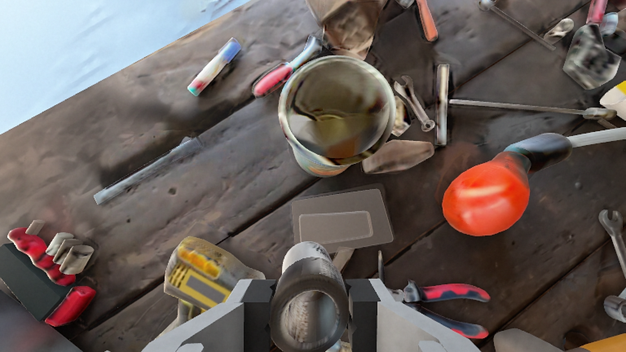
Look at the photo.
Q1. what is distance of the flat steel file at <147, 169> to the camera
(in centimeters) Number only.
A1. 30.2

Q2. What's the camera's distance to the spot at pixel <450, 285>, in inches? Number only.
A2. 10.9

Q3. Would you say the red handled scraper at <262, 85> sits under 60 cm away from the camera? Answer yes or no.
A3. yes

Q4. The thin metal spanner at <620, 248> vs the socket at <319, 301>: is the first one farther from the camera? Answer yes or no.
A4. yes

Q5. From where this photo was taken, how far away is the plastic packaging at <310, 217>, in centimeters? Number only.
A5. 28.4

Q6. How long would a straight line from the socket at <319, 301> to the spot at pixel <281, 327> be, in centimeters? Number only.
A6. 2.7

